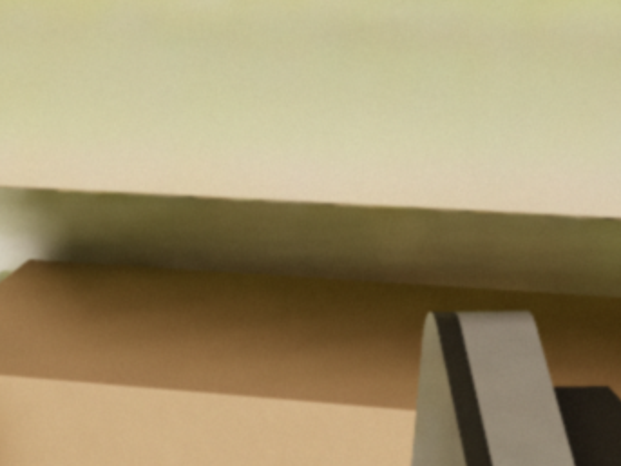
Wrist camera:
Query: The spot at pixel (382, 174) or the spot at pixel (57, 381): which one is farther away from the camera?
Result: The spot at pixel (57, 381).
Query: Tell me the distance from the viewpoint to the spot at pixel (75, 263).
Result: Roughly 405 mm.
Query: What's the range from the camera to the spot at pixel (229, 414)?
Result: Roughly 336 mm.
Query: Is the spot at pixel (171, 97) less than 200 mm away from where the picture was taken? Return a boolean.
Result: True
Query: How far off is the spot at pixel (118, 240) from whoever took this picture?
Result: Roughly 406 mm.
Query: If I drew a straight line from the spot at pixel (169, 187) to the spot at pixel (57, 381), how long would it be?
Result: Roughly 213 mm.
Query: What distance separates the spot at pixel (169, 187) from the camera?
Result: Roughly 136 mm.
